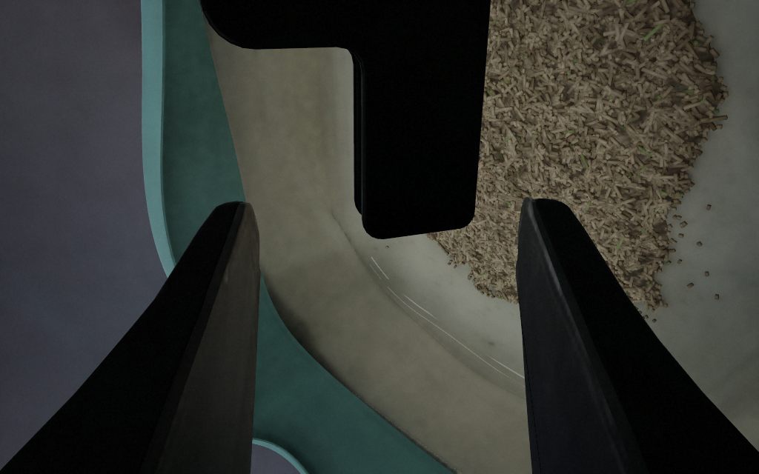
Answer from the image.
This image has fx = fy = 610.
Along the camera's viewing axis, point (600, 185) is 11.8 inches out.
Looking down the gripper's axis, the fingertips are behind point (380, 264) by 11.6 inches.
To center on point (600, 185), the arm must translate right.
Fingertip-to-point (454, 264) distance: 12.7 inches.
